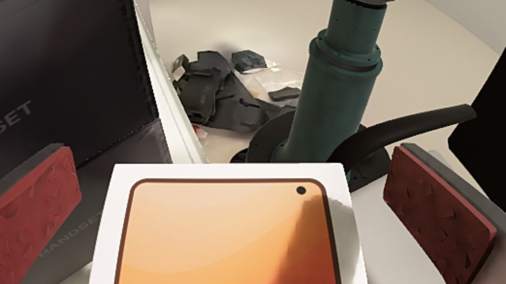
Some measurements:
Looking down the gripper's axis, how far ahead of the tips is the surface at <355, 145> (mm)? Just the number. 365
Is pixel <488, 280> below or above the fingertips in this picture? below
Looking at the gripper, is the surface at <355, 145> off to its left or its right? right
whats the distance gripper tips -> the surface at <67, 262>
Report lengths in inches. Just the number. 7.3
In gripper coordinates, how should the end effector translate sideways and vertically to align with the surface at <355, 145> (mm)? right 199; down 135
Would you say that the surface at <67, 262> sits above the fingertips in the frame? no
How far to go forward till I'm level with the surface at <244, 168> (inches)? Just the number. 0.8
